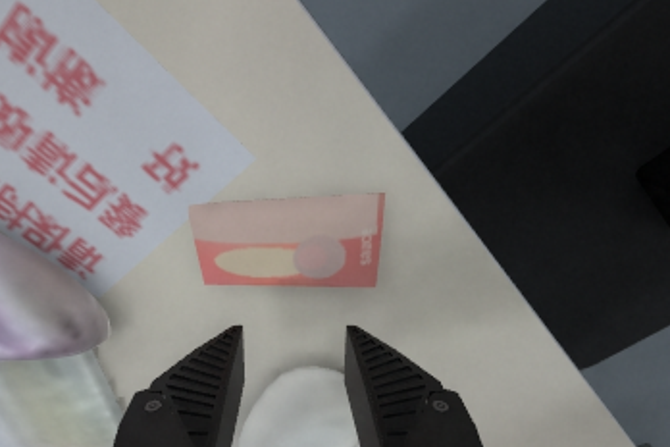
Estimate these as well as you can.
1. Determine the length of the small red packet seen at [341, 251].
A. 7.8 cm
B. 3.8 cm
A
